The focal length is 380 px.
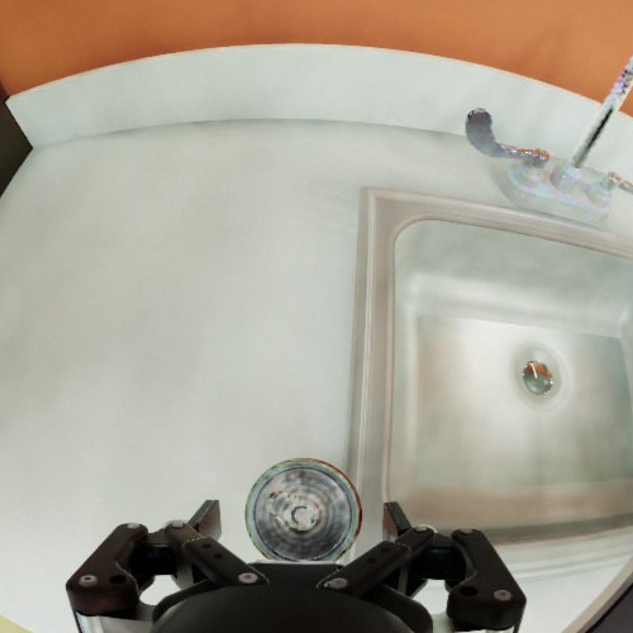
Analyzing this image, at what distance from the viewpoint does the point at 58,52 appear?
0.340 m

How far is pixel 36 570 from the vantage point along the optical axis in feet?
0.702

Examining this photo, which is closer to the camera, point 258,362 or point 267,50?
point 258,362

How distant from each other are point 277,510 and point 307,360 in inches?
6.00

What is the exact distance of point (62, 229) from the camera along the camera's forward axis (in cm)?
37.6

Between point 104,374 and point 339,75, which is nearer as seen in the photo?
point 104,374

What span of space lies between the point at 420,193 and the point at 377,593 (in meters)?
0.371

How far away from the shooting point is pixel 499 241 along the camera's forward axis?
15.09 inches

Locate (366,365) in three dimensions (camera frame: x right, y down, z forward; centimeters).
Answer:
(3.9, 3.8, 29.6)

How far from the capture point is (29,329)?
318 mm

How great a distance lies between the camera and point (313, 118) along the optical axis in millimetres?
445

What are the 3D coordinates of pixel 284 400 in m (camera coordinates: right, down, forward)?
(-0.025, 0.064, 0.286)

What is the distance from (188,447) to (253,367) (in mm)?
82

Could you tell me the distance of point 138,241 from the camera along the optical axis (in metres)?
0.361

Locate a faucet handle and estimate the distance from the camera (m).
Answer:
(484, 141), 0.322 m

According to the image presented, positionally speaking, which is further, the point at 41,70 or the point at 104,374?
the point at 41,70

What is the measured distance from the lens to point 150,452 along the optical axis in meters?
0.267

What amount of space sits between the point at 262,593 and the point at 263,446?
216mm
